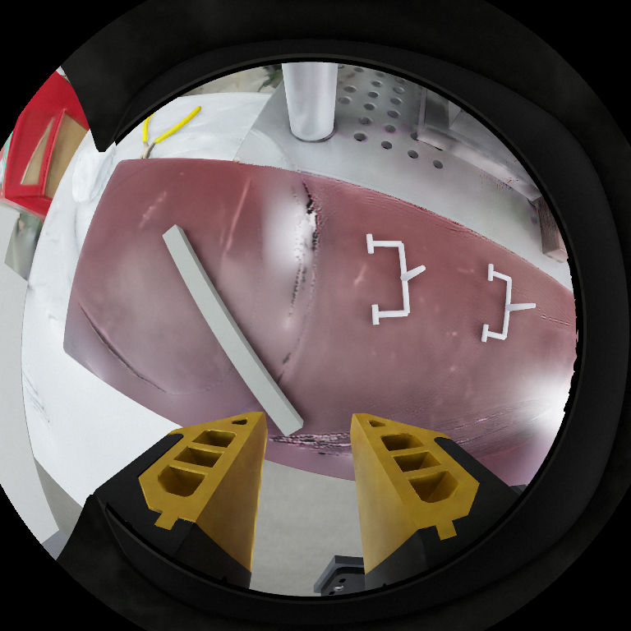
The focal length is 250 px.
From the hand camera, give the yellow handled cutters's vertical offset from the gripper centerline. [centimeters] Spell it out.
Up by twenty-one centimetres.

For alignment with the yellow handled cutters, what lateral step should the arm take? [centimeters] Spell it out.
Left by twenty-four centimetres.

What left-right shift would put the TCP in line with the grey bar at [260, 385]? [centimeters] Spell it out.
Left by three centimetres.

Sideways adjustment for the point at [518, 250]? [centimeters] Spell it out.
Right by twenty centimetres.

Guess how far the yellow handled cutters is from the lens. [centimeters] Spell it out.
Twenty-four centimetres.

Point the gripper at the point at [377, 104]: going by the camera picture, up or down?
Up.

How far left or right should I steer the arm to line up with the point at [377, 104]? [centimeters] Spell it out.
Right by seven centimetres.

